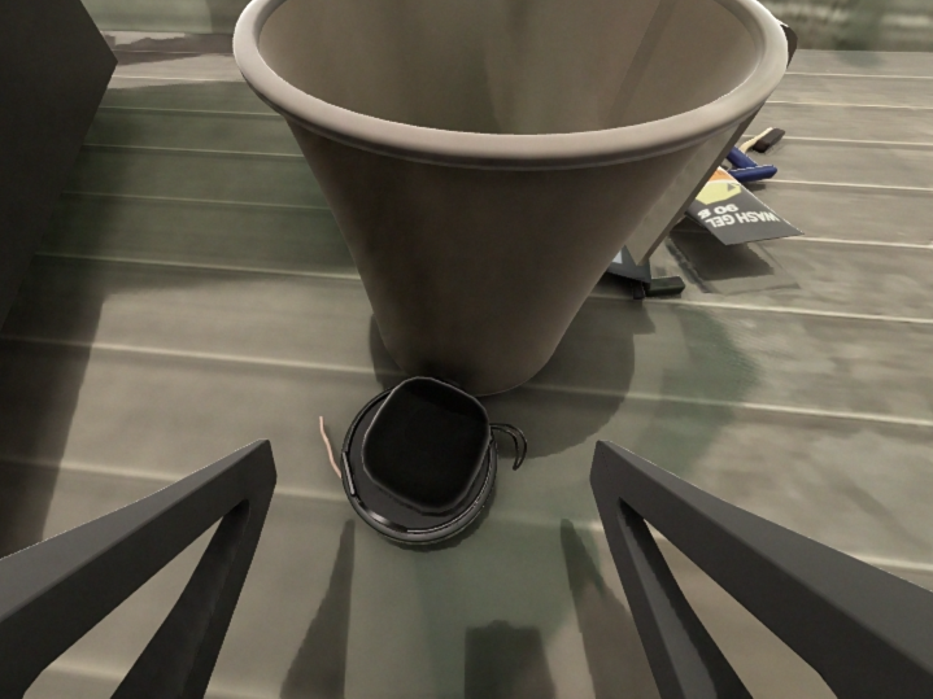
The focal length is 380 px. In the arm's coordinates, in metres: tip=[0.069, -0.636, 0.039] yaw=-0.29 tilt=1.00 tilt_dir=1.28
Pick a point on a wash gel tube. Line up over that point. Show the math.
Wash gel tube: at (731, 205)
Spot straight below the gripper: (435, 488)
Gap right in the image ≈ 0.177 m
Gap up in the image ≈ 0.158 m
Image right, in the arm's axes = (cos(yaw), sin(yaw)) = (cos(-0.29), sin(-0.29)) = (0.958, -0.286)
Image up, in the arm's axes = (-sin(yaw), cos(yaw)) = (0.286, 0.958)
Move = gap right × image right + gap up × image up = 0.177 × (0.958, -0.286) + 0.158 × (0.286, 0.958) = (0.215, 0.101) m
Target = tip + move = (0.069, -0.636) + (0.215, 0.101) = (0.284, -0.535) m
Length of the move = √(0.215² + 0.101²) = 0.238 m
Lined up before moving (within 0.02 m)? 0.238 ≥ 0.02, so no
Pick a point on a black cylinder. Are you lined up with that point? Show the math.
Black cylinder: at (386, 471)
Spot straight below the gripper: (435, 488)
Gap right in the image ≈ -0.018 m
Gap up in the image ≈ 0.006 m
Image right, in the arm's axes = (cos(yaw), sin(yaw)) = (cos(-0.29), sin(-0.29)) = (0.958, -0.286)
Image up, in the arm's axes = (-sin(yaw), cos(yaw)) = (0.286, 0.958)
Move = gap right × image right + gap up × image up = -0.018 × (0.958, -0.286) + 0.006 × (0.286, 0.958) = (-0.016, 0.011) m
Target = tip + move = (0.069, -0.636) + (-0.016, 0.011) = (0.053, -0.625) m
Length of the move = √((-0.016)² + 0.011²) = 0.019 m
Lined up (within 0.02 m)? 0.019 < 0.02, so yes
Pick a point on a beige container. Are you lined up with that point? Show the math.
Beige container: at (482, 100)
Spot straight below the gripper: (435, 488)
Gap right in the image ≈ 0.024 m
Gap up in the image ≈ 0.162 m
Image right, in the arm's axes = (cos(yaw), sin(yaw)) = (cos(-0.29), sin(-0.29)) = (0.958, -0.286)
Image up, in the arm's axes = (-sin(yaw), cos(yaw)) = (0.286, 0.958)
Move = gap right × image right + gap up × image up = 0.024 × (0.958, -0.286) + 0.162 × (0.286, 0.958) = (0.069, 0.148) m
Target = tip + move = (0.069, -0.636) + (0.069, 0.148) = (0.138, -0.488) m
Length of the move = √(0.069² + 0.148²) = 0.163 m
Lined up (within 0.02 m)? 0.163 ≥ 0.02, so no
